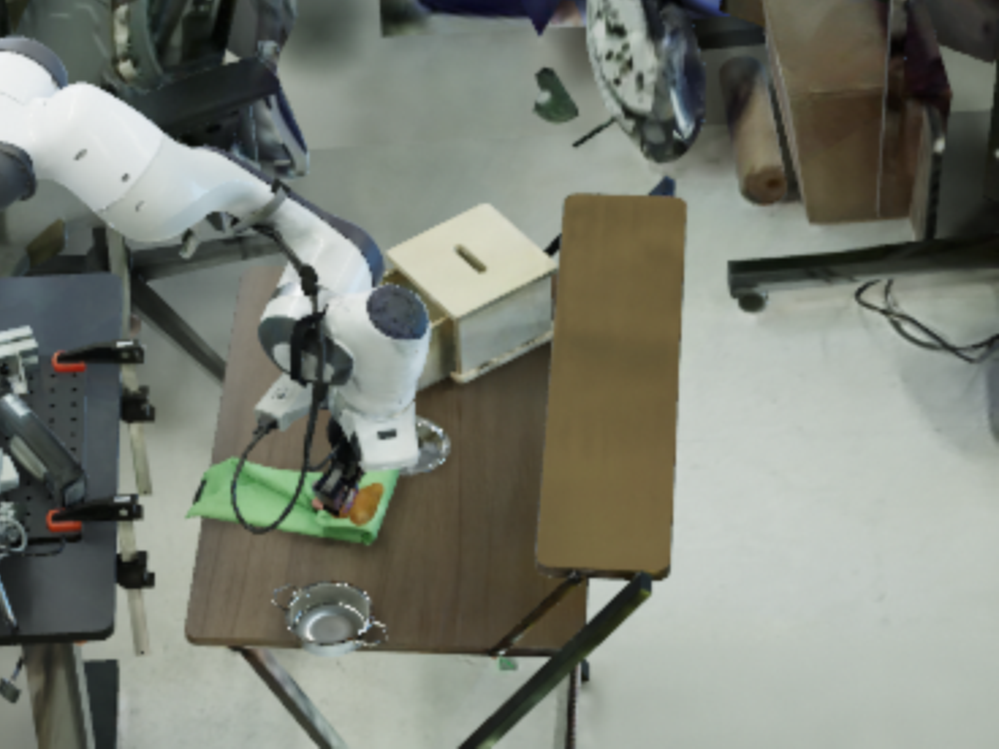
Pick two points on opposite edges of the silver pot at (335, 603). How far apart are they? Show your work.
Real size ~ 9.8 cm
Edge pixels: (288, 626), (374, 610)
Size in pixels = sqrt((374 - 288)**2 + (626 - 610)**2) = 87 px
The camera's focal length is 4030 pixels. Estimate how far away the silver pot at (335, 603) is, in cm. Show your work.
Distance from the camera = focal length * real size / size in pixels = 4030 * 9.8 / 87 = 454.0 cm
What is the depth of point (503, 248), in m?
4.79
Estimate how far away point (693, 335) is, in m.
5.89
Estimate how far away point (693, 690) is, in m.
5.37
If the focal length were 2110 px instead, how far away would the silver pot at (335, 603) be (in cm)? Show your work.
Distance from the camera = focal length * real size / size in pixels = 2110 * 9.8 / 87 = 237.7 cm
